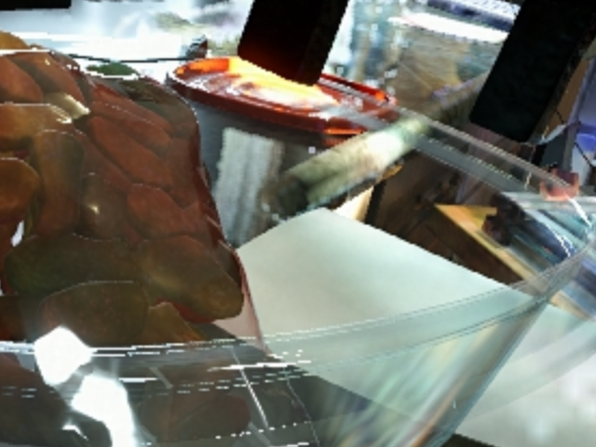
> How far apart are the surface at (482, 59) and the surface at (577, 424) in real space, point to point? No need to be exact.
roughly 76 centimeters
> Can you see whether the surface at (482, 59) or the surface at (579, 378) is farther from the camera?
the surface at (482, 59)
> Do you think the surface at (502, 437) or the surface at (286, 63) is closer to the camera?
the surface at (286, 63)
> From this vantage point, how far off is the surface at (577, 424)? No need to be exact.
roughly 24 centimeters
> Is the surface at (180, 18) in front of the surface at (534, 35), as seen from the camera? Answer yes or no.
no
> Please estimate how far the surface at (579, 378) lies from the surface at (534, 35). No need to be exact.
roughly 12 centimeters
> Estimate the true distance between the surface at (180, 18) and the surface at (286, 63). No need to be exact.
roughly 72 centimeters
